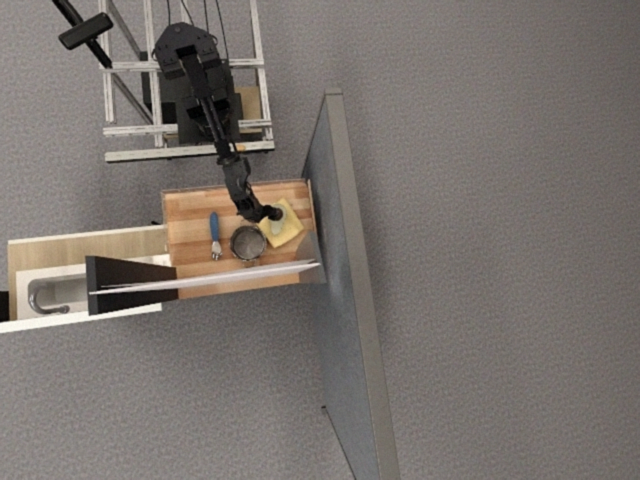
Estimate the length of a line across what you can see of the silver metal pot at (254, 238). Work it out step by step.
Physical span ≈ 10.0 cm
Edges: (238, 257), (257, 228)
Span in the image = √((257 − 238)² + (257 − 228)²) = 35 px
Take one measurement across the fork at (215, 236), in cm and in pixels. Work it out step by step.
Physical span ≈ 12.1 cm
Edges: (213, 212), (217, 255)
Span in the image = √((217 − 213)² + (255 − 212)²) = 43 px
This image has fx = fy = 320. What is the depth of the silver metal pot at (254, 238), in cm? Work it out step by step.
Distance from the camera = focal length × physical span / span in the image = 320 × 10.0 / 35 = 91.4 cm
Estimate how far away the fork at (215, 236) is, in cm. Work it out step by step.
Distance from the camera = focal length × physical span / span in the image = 320 × 12.1 / 43 = 90.0 cm
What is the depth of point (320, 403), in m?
1.460
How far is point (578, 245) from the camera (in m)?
1.756
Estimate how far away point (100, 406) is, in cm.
133.3
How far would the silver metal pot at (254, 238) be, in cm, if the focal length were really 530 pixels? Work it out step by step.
Distance from the camera = focal length × physical span / span in the image = 530 × 10.0 / 35 = 151.4 cm
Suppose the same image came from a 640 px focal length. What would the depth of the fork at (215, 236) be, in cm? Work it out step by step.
Distance from the camera = focal length × physical span / span in the image = 640 × 12.1 / 43 = 180.1 cm
